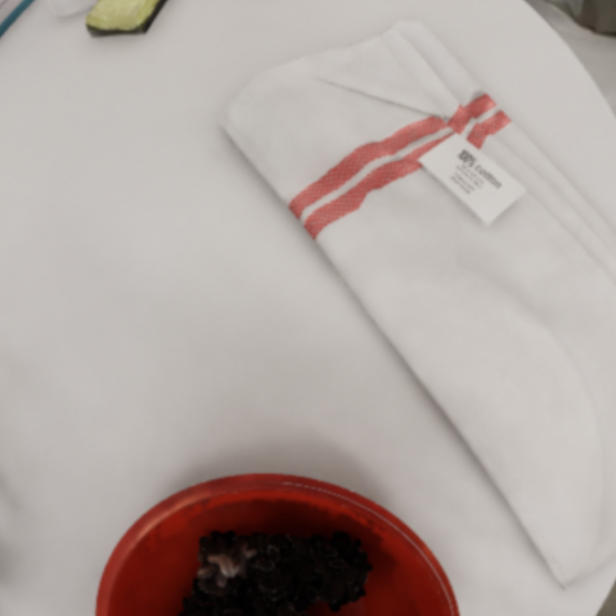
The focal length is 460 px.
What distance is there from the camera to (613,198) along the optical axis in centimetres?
24.8

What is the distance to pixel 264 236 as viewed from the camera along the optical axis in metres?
0.246

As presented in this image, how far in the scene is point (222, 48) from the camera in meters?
0.281

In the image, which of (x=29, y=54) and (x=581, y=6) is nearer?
(x=29, y=54)

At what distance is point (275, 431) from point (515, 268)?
15.3cm

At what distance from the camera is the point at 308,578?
179mm

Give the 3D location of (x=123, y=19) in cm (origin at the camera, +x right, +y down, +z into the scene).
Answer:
(-13.2, -21.7, 27.2)

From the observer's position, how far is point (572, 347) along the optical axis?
0.219 m

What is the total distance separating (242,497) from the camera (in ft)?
0.586

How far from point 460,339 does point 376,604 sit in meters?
0.143

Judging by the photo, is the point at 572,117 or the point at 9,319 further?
the point at 572,117

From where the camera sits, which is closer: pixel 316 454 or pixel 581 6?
pixel 316 454

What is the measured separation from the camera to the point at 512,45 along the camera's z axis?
27.8 centimetres

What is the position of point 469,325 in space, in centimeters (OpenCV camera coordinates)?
(8.3, 0.7, 22.4)

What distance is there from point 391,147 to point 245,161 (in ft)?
0.272

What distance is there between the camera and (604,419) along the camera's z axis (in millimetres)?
209

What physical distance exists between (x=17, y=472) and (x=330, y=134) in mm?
260
